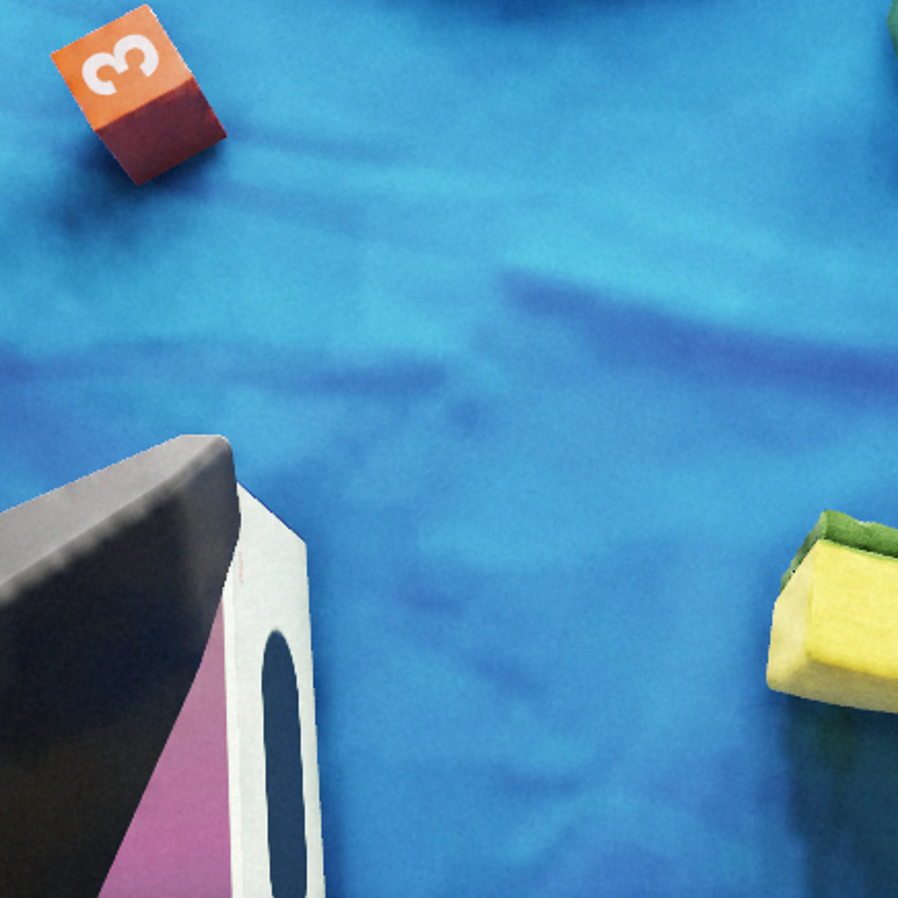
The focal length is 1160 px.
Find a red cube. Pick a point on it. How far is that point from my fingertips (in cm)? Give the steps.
Where the fingertips would meet: pixel (694, 497), depth ≈ 11.0 cm
Red cube: pixel (116, 97), depth ≈ 31.0 cm
Ahead = object depth - fingertip depth = 31.0 - 11.0 = 20.0 cm
Right of the fingertips ≈ -13.4 cm
Down from the fingertips ≈ -9.0 cm
Total distance = √(ahead² + right² + down²) = √(20.0² + (-13.4)² + (-9.0)²) = 25.7 cm
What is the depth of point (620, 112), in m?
0.340
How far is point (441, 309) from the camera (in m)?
0.320
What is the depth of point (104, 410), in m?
0.312
